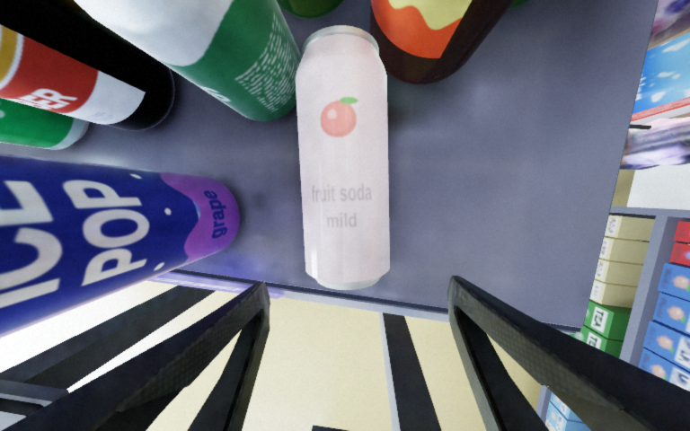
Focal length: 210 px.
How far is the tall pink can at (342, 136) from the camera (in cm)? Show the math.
Actual size: about 14.3 cm
Endpoints: (340, 25), (345, 289)
Size in the image = sqrt((345 - 340)^2 + (289 - 25)^2) = 264 px
Distance = focal length * actual size / size in the image = 210 * 14.3 / 264 = 11.4 cm
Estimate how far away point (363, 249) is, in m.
0.120
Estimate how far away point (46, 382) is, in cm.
25.8
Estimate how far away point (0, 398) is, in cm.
20.8
